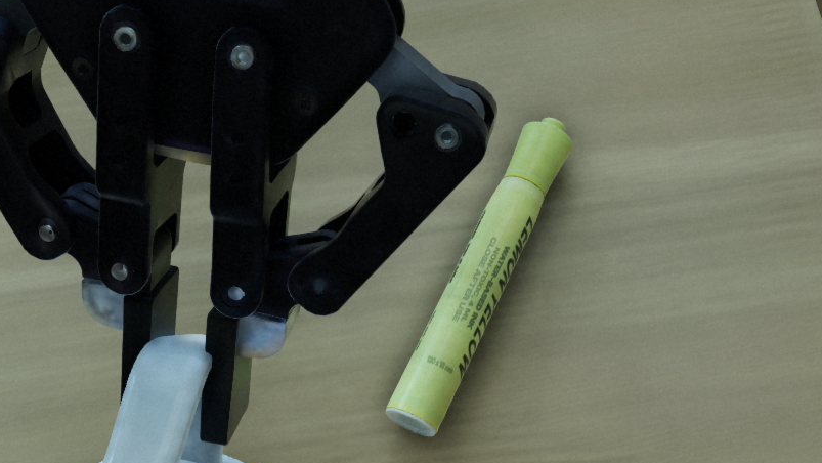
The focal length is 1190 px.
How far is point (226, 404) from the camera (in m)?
0.29
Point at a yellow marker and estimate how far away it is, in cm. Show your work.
Pixel: (460, 336)
Endpoints: (407, 429), (527, 180)
Apparent span = √((527 − 407)² + (429 − 180)²) = 276 px
Real span ≈ 9.4 cm
Distance = focal length × real span ÷ apparent span = 1190 × 9.4 ÷ 276 = 40.5 cm
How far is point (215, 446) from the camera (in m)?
0.32
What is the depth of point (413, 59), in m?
0.25
